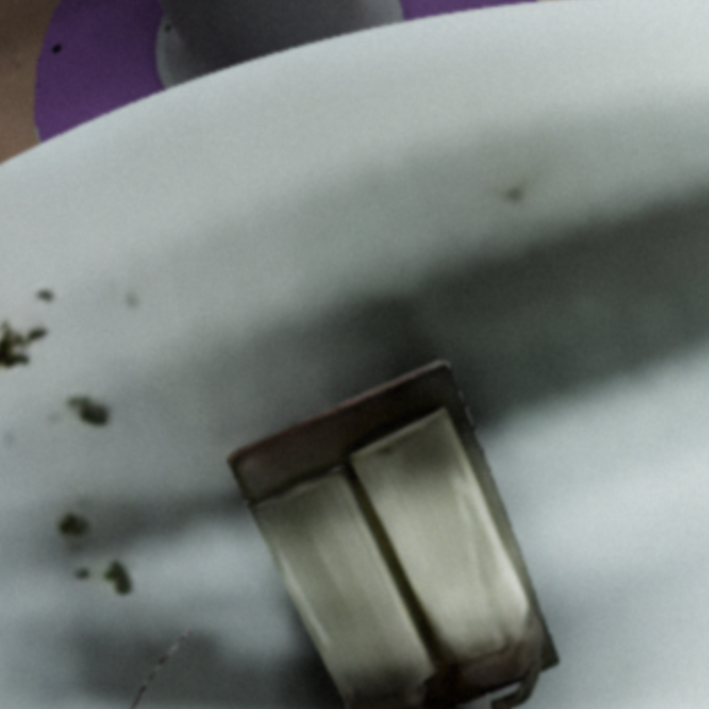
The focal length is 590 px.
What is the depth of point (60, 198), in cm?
10.7
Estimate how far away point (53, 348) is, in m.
0.111
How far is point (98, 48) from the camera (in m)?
0.503
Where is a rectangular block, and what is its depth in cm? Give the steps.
Position in the image: (373, 564)
Edge pixels: (299, 613), (508, 520)
Apparent size = √((508 - 299)² + (613 - 520)²) = 229 px
Actual size ≈ 4.2 cm
Distance from the camera = focal length × actual size / apparent size = 590 × 4.2 / 229 = 10.8 cm
